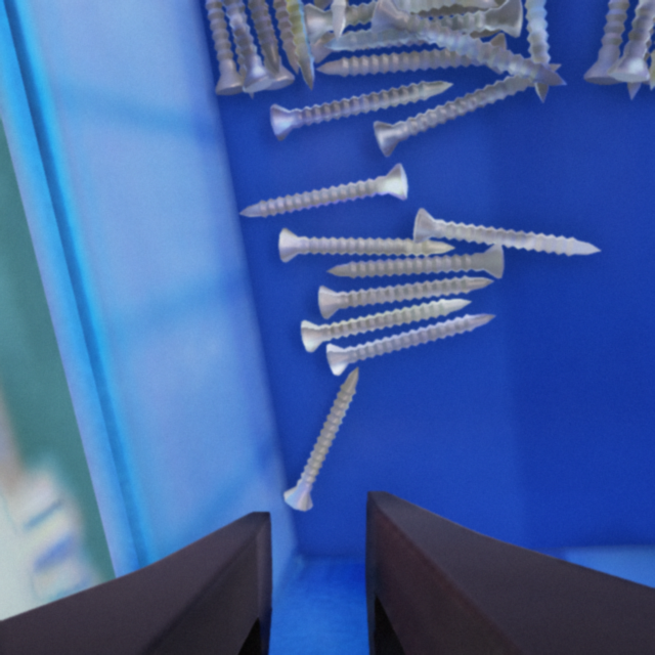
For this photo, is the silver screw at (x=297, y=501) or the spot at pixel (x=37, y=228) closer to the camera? For the silver screw at (x=297, y=501) versus the spot at pixel (x=37, y=228), closer to the camera is the spot at pixel (x=37, y=228).
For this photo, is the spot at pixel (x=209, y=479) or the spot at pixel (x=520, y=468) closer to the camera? For the spot at pixel (x=209, y=479) versus the spot at pixel (x=520, y=468), closer to the camera is the spot at pixel (x=209, y=479).
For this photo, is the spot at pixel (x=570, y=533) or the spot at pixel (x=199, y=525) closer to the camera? For the spot at pixel (x=570, y=533) versus the spot at pixel (x=199, y=525), closer to the camera is the spot at pixel (x=199, y=525).
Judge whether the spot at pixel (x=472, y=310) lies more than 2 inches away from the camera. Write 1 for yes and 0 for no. 1
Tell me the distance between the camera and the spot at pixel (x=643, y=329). Measured from the camera, the spot at pixel (x=643, y=329) is 4.0 inches away.
